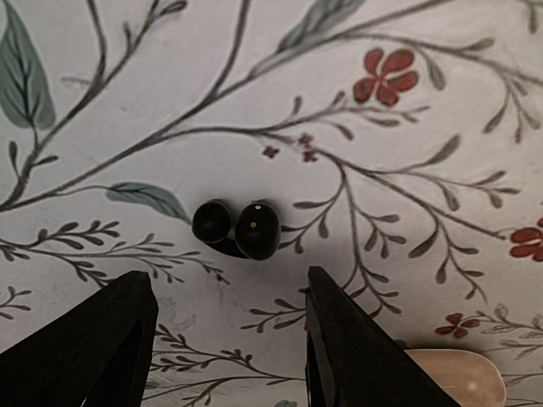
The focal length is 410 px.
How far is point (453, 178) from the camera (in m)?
0.120
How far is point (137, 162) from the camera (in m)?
0.120
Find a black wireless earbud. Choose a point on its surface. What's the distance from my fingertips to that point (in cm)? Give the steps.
Where the fingertips would meet: at (229, 289), depth ≈ 11.2 cm
Black wireless earbud: at (263, 232), depth ≈ 11.4 cm
Ahead = object depth - fingertip depth = 11.4 - 11.2 = 0.2 cm
Right of the fingertips ≈ 0.9 cm
Down from the fingertips ≈ -1.5 cm
Total distance = sqrt(ahead^2 + right^2 + down^2) = sqrt(0.2^2 + 0.9^2 + (-1.5)^2) = 1.8 cm
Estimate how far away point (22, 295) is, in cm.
15.6
